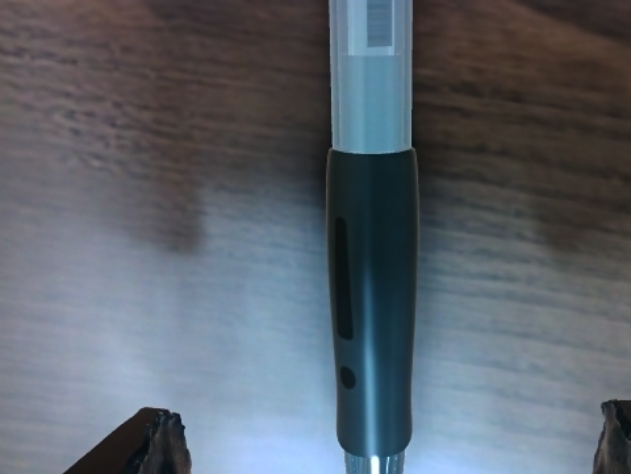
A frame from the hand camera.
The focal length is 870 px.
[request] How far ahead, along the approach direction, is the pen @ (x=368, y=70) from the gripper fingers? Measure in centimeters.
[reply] Approx. 2.7 centimeters.
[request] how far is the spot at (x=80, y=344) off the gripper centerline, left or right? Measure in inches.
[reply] Left by 1.7 inches.
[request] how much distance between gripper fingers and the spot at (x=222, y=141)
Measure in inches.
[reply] Approx. 1.8 inches.
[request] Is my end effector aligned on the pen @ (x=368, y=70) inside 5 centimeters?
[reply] Yes.
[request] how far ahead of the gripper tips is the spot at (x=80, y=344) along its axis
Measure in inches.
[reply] Approx. 1.0 inches.
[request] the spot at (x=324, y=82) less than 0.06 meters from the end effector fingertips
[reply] Yes.
